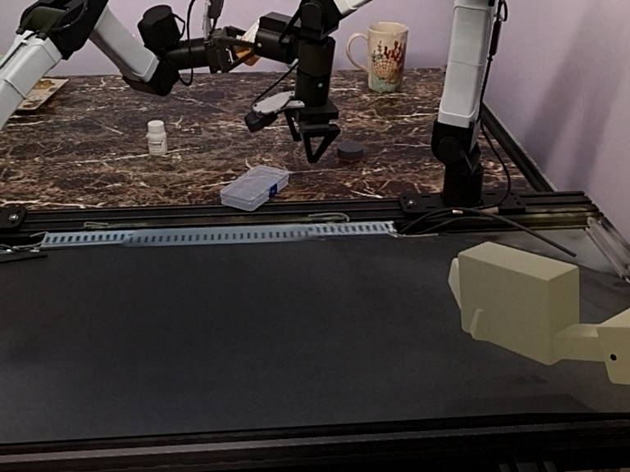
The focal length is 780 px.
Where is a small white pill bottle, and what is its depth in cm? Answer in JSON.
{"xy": [161, 144], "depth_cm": 144.5}
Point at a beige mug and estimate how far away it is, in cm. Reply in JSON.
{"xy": [393, 42], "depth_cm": 170.8}
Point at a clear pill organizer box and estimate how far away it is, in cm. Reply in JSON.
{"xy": [267, 179], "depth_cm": 131.8}
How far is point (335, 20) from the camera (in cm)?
118.2
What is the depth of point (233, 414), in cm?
84.3
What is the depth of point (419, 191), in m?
1.332
